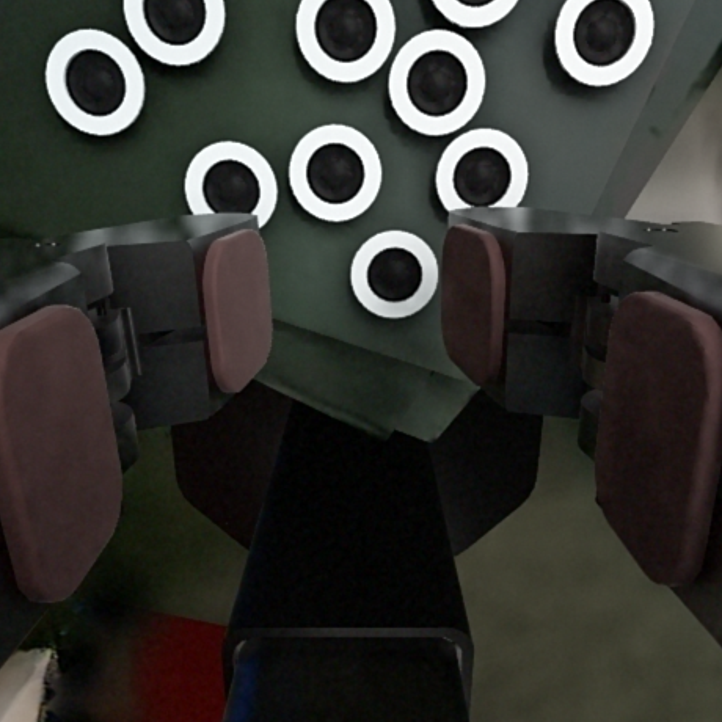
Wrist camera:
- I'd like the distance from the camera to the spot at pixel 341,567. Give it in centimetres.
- 39.6 cm.
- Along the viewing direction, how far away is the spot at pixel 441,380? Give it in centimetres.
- 24.5 cm.
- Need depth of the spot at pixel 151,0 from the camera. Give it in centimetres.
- 17.2 cm.
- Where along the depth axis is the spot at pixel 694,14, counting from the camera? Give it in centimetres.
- 19.2 cm.
